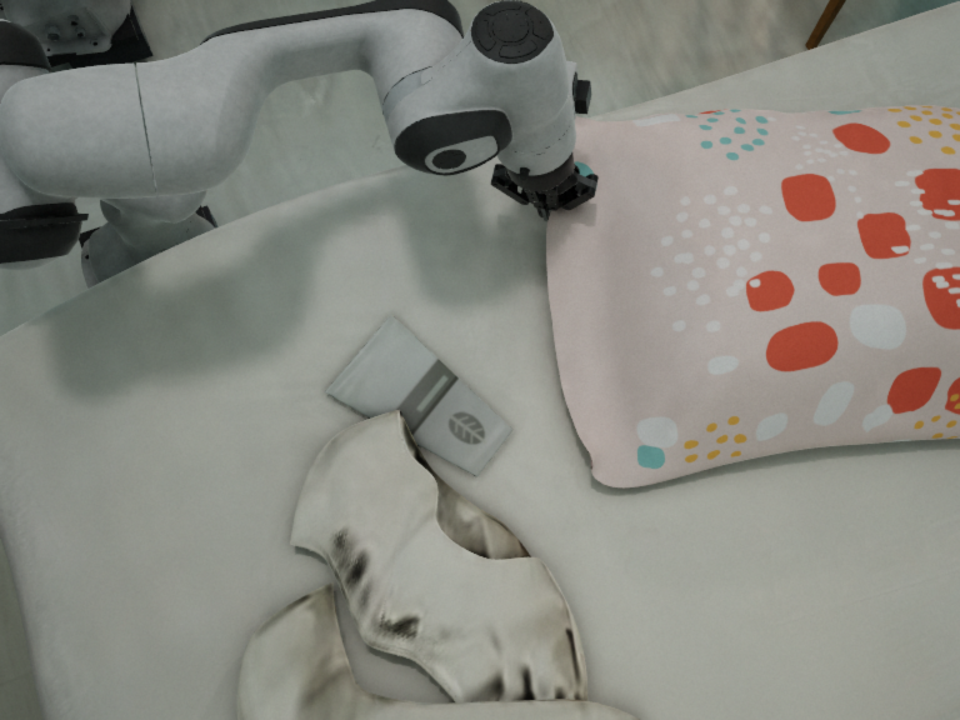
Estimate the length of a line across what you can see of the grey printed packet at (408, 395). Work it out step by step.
True size ≈ 20.6 cm
Edge pixels: (358, 352), (487, 463)
Size in pixels = √((487 - 358)² + (463 - 352)²) = 170 px
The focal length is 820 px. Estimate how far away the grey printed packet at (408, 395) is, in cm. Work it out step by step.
Depth = focal length · true size / size in pixels = 820 · 20.6 / 170 = 99.4 cm
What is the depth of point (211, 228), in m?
1.371
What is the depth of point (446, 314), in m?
1.022
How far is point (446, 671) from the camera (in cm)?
88.4
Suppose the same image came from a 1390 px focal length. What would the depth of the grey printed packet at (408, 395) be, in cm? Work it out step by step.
Depth = focal length · true size / size in pixels = 1390 · 20.6 / 170 = 168.4 cm
